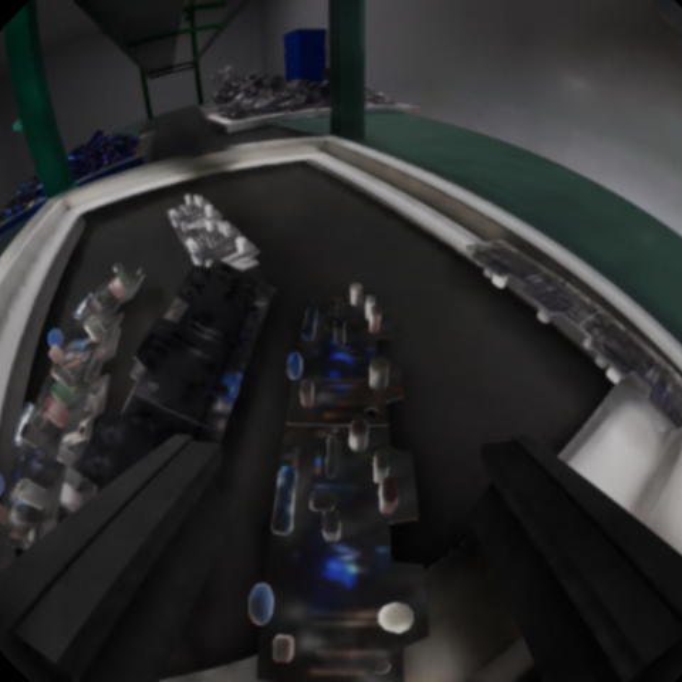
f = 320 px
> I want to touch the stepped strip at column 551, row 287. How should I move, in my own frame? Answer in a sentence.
You'd move 102 millimeters to the right, 47 millimeters up and 80 millimeters forward.
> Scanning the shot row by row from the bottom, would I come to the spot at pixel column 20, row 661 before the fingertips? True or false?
True.
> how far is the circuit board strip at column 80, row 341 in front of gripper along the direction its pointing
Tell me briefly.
49 millimeters or so.
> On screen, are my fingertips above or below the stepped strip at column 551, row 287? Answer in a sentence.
In the photo, the fingertips are below the stepped strip at column 551, row 287.
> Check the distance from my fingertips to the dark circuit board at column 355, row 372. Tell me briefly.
Estimated at 53 millimeters.
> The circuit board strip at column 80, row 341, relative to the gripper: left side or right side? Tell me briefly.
Left, judging by the image.
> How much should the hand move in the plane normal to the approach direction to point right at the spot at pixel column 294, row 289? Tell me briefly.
It's 30 millimeters to the left and 43 millimeters up.
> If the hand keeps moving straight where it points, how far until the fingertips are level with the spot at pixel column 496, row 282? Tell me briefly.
Roughly 96 millimeters ahead of the tips.
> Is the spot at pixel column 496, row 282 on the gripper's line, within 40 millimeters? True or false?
false
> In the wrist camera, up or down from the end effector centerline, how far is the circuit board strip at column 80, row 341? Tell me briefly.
A correction of 24 millimeters up.
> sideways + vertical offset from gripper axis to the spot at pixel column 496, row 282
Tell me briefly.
Move 77 millimeters to the right and 49 millimeters up.
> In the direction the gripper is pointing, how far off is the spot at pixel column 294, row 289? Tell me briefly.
Approx. 105 millimeters.
